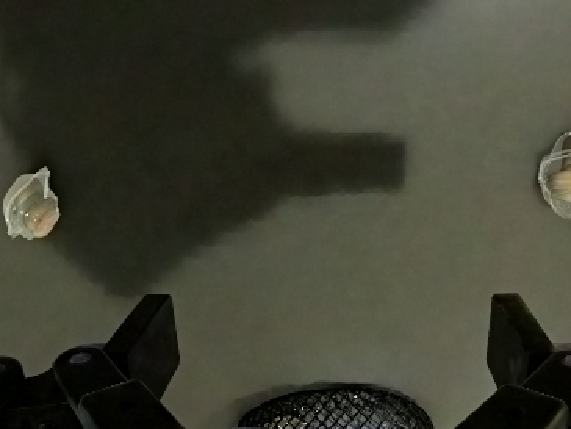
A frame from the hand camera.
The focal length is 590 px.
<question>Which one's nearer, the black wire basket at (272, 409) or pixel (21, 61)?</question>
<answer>It looks like pixel (21, 61) is nearer.</answer>
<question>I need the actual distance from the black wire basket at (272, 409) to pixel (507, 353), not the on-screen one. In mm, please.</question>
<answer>Roughly 333 millimeters in a straight line.</answer>
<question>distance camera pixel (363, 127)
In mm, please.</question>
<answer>Roughly 320 millimeters from the viewpoint.</answer>
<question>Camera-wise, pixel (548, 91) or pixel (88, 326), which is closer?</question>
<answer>Pixel (548, 91) is in front.</answer>
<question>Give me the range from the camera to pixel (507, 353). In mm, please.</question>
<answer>Somewhere near 128 millimeters.</answer>
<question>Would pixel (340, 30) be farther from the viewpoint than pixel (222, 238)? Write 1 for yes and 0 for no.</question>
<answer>0</answer>
